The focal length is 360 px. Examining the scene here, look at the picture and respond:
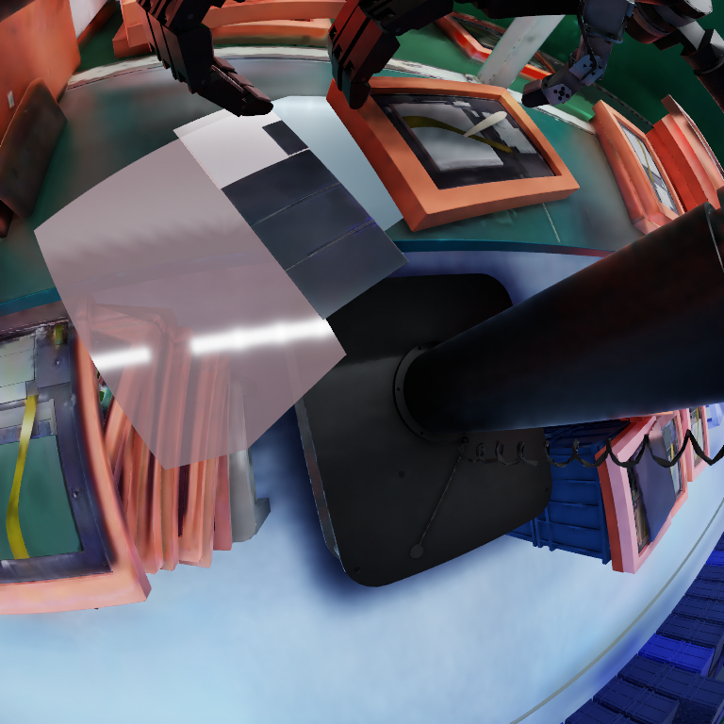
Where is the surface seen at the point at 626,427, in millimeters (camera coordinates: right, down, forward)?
(658, 163, 704)

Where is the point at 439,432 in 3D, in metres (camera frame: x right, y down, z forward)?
(0.144, 0.130, 0.637)

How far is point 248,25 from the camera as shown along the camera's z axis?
32.0cm

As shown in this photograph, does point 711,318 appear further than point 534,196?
No

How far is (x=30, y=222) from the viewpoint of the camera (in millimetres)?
227

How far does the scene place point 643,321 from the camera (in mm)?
214

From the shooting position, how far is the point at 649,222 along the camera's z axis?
512 millimetres

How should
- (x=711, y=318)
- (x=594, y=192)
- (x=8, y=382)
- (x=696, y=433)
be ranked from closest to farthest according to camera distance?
(x=711, y=318) → (x=8, y=382) → (x=594, y=192) → (x=696, y=433)

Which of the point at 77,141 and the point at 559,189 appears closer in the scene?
the point at 77,141

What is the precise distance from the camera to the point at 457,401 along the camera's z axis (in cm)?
49.5

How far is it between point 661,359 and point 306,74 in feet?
1.692

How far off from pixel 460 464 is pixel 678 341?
538 millimetres

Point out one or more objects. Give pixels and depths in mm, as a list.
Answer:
- chipped white rail (287,52): 362 mm
- dark brown block (22,177): 199 mm
- tray (106,501): 253 mm

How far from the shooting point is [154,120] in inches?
11.32

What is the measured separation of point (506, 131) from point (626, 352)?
0.375 meters

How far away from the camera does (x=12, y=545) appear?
0.193 meters

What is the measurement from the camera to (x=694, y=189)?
20.94 inches

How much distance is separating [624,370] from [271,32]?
60.3cm
